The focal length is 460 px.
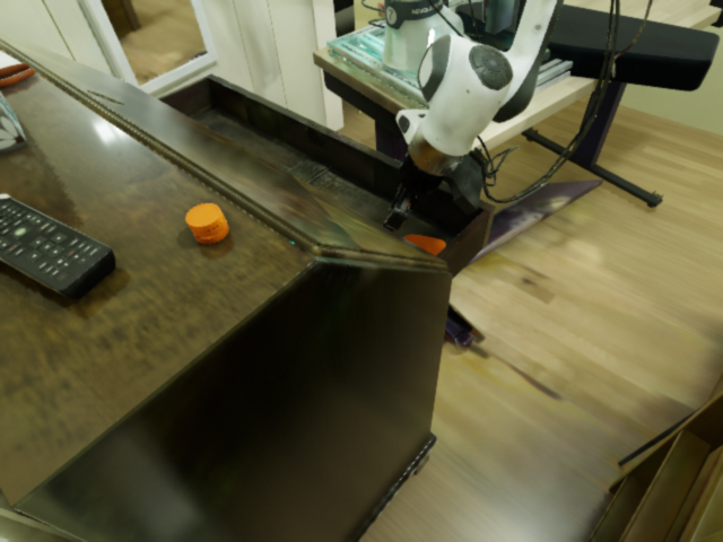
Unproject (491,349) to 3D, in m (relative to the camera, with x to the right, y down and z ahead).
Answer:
(0.433, 0.261, 1.524)

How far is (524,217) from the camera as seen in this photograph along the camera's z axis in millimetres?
1850

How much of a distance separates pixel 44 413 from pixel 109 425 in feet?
0.166

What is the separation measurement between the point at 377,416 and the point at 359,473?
0.163 meters

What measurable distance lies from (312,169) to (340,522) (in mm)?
761

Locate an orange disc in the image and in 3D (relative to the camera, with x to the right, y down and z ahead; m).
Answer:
(202,218), at (-0.143, -0.047, 0.414)

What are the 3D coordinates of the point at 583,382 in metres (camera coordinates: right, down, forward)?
(0.690, 0.346, 1.428)

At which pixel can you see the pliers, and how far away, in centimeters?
(16,78), 65.5 centimeters

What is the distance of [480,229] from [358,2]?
67.45 inches

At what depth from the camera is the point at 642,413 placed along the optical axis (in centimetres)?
135.1

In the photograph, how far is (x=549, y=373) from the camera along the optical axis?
57.28 inches

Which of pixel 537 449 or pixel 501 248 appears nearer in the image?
pixel 537 449

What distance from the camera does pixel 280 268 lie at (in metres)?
0.397

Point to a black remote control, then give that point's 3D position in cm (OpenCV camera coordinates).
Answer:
(73, 269), at (-23.9, -0.1, 38.1)

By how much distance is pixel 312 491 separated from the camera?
68.1 cm

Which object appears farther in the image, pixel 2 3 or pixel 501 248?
pixel 501 248

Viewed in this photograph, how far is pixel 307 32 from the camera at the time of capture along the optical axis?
199.1 cm

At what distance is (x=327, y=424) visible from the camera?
59.3 cm

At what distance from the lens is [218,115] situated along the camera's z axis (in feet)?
4.224

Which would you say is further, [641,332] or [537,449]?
[641,332]

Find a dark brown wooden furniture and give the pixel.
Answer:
(241, 180)
